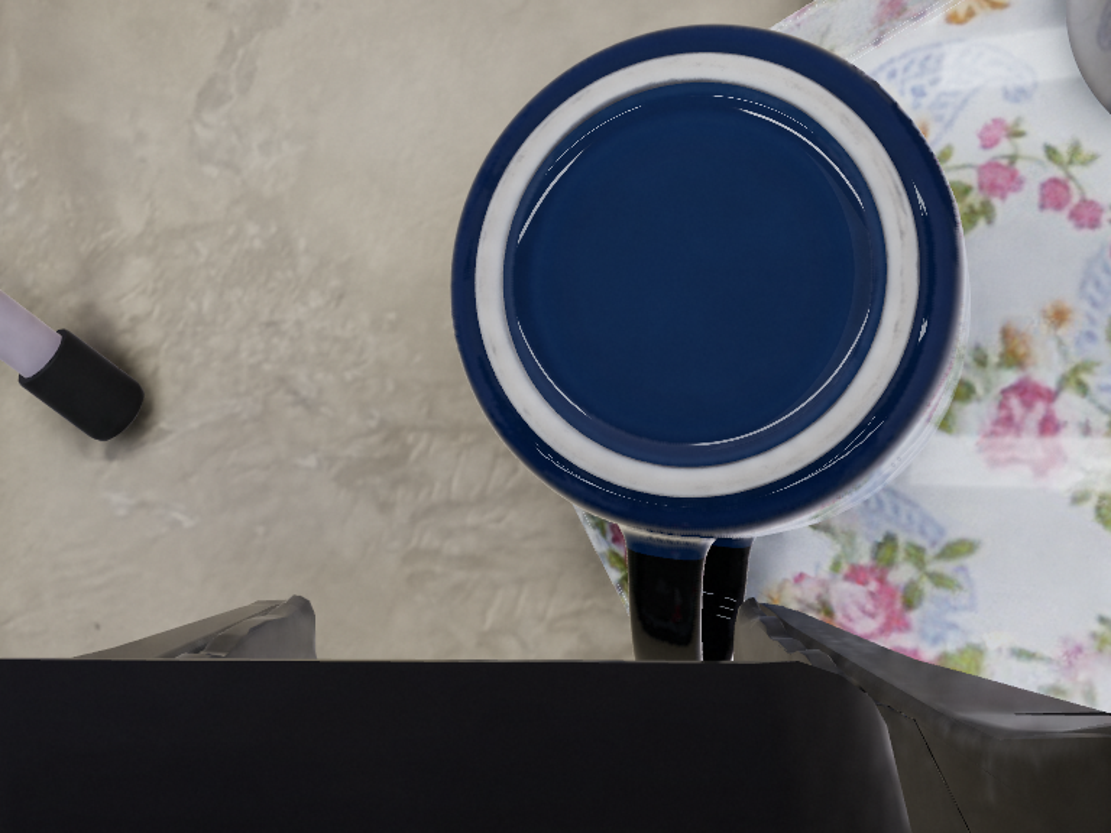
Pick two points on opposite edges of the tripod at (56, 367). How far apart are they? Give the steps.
Physical size: about 1.7 cm
Opposite edges: (36, 396), (79, 338)
Apparent size = sqrt((79 - 36)^2 + (396 - 338)^2) = 72 px
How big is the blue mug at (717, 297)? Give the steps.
Physical size: about 8.3 cm
Opposite edges: (574, 64), (847, 509)
Apparent size = sqrt((847 - 574)^2 + (509 - 64)^2) = 522 px
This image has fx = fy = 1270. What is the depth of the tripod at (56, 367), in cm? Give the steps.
Depth = focal length * physical size / apparent size = 1270 * 1.7 / 72 = 30.0 cm
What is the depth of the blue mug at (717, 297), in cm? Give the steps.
Depth = focal length * physical size / apparent size = 1270 * 8.3 / 522 = 20.2 cm
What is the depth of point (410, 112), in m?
0.309
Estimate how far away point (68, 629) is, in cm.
33.0
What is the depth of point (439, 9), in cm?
30.8
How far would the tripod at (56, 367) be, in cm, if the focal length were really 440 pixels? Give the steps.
Depth = focal length * physical size / apparent size = 440 * 1.7 / 72 = 10.4 cm
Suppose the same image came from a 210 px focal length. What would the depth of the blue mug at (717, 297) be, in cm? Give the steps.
Depth = focal length * physical size / apparent size = 210 * 8.3 / 522 = 3.3 cm
